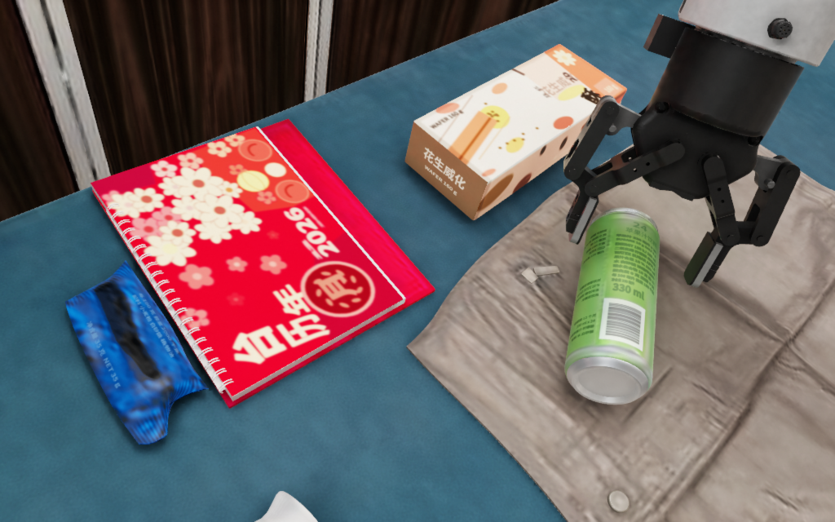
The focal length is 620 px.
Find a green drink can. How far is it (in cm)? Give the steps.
Location: (612, 241)
Edge pixels: (606, 404), (617, 208)
Size in pixels = sqrt((617 - 606)**2 + (404 - 208)**2) = 196 px
Physical size ~ 15.2 cm
Distance = focal length * physical size / size in pixels = 620 * 15.2 / 196 = 48.1 cm
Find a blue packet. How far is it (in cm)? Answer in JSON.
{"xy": [143, 355], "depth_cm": 38.1}
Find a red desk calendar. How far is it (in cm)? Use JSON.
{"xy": [287, 224], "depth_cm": 47.3}
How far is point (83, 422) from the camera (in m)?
0.367
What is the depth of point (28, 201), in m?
0.959
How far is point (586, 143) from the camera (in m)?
0.424
